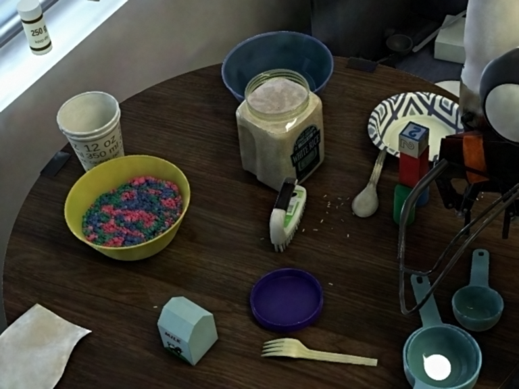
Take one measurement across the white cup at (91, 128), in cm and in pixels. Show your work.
Physical span: about 8.0 cm
Opposite edges: (68, 139), (119, 117)
Span in pixels = sqrt((119 - 68)^2 + (139 - 117)^2) = 56 px
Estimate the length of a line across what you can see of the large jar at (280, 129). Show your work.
Physical span: about 12.3 cm
Opposite edges: (238, 135), (323, 125)
Span in pixels = sqrt((323 - 238)^2 + (135 - 125)^2) = 86 px
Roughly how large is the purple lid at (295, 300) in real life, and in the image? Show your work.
Physical span: about 9.6 cm
Opposite edges: (250, 300), (322, 300)
Span in pixels = 322 - 250 = 72 px
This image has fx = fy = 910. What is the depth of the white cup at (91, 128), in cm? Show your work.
Distance = focal length * physical span / span in pixels = 910 * 8.0 / 56 = 130.0 cm
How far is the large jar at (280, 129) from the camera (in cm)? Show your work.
Distance = focal length * physical span / span in pixels = 910 * 12.3 / 86 = 130.2 cm
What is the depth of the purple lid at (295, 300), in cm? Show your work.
Distance = focal length * physical span / span in pixels = 910 * 9.6 / 72 = 121.3 cm
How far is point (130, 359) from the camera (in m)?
1.172
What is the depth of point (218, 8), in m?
2.371
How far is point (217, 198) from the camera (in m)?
1.346
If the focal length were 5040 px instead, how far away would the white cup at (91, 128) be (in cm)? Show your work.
Distance = focal length * physical span / span in pixels = 5040 * 8.0 / 56 = 720.0 cm
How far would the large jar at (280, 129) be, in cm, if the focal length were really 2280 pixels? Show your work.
Distance = focal length * physical span / span in pixels = 2280 * 12.3 / 86 = 326.1 cm
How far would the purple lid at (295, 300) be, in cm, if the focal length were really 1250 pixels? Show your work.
Distance = focal length * physical span / span in pixels = 1250 * 9.6 / 72 = 166.7 cm
